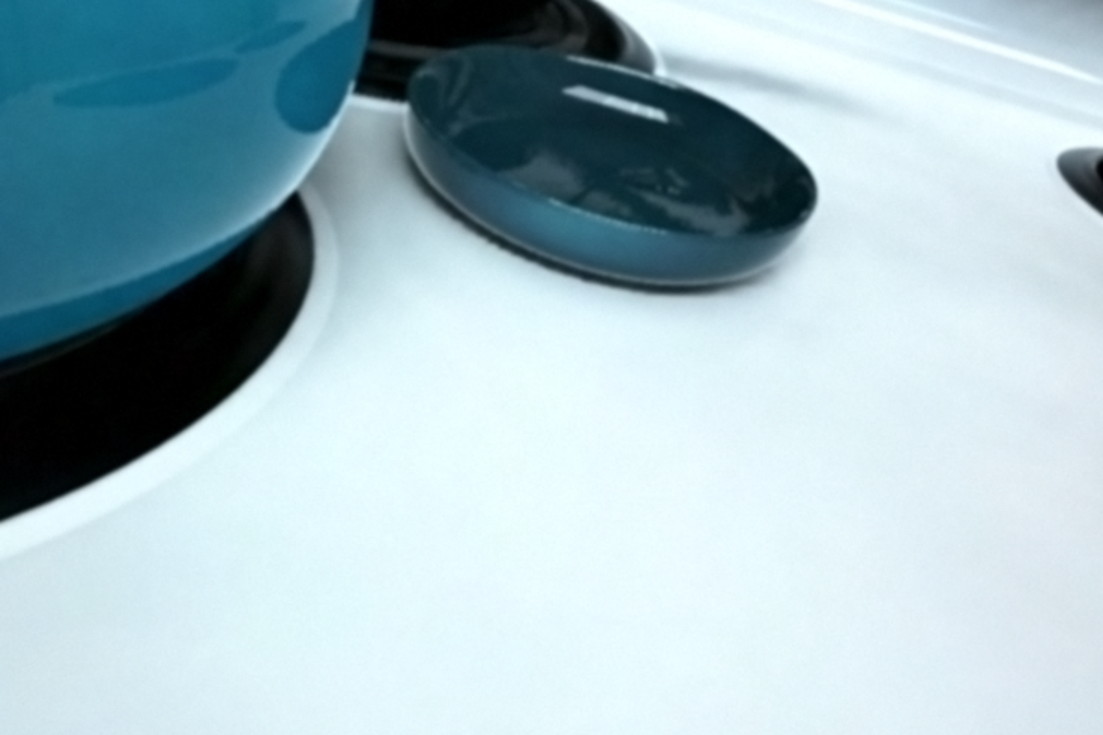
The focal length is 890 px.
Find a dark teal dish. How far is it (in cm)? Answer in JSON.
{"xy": [658, 211], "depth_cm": 26.8}
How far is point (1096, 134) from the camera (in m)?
0.49
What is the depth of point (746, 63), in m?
0.45
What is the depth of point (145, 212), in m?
0.12
